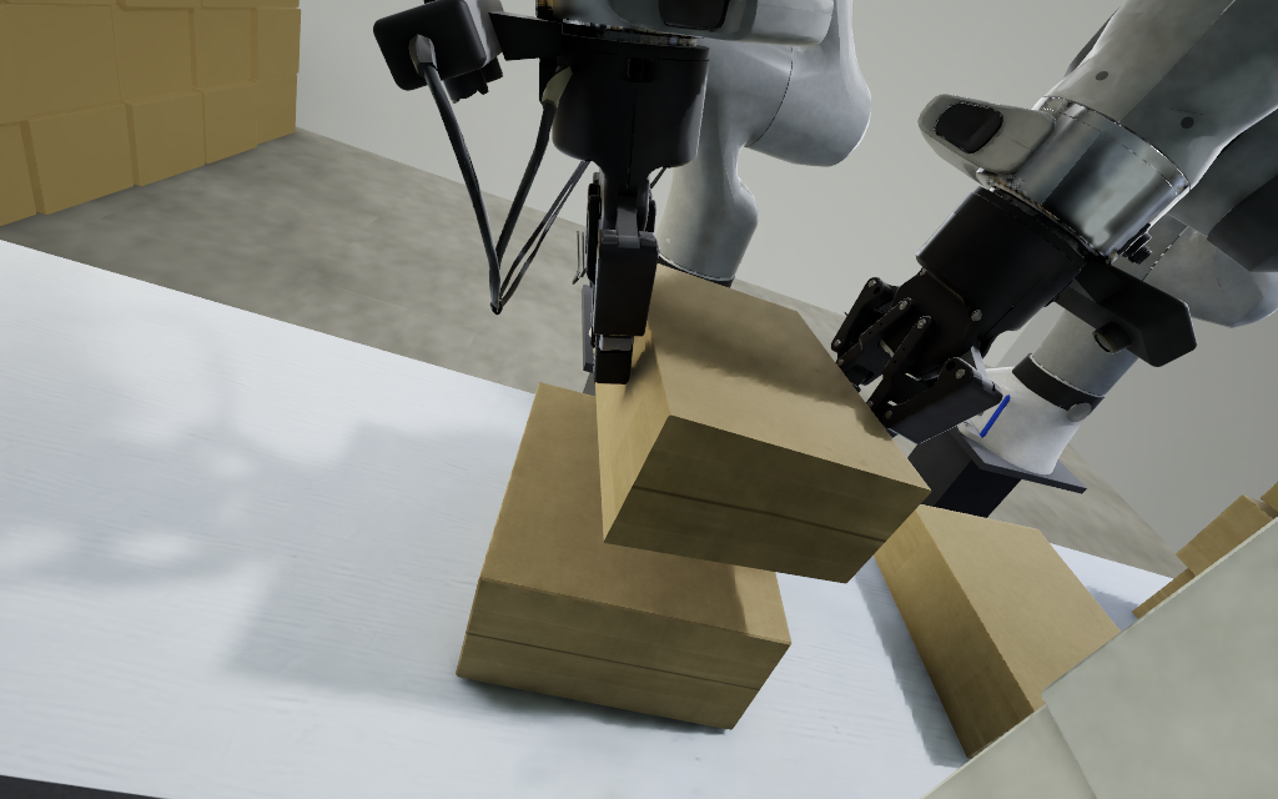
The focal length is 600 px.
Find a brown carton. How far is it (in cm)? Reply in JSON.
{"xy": [809, 490], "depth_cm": 30.4}
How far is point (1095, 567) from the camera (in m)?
0.785
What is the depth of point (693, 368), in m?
0.326
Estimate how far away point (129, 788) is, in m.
0.292
